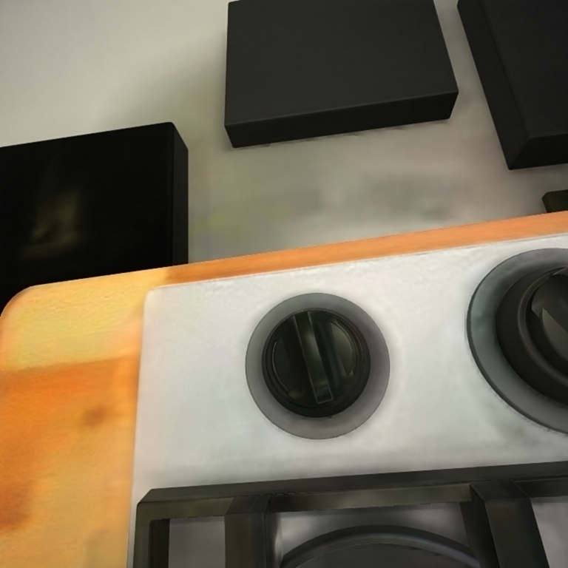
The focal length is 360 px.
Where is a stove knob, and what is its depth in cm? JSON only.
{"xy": [323, 345], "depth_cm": 11.0}
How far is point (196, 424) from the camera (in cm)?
12.3
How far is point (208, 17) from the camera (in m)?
1.12
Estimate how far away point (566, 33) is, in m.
0.77
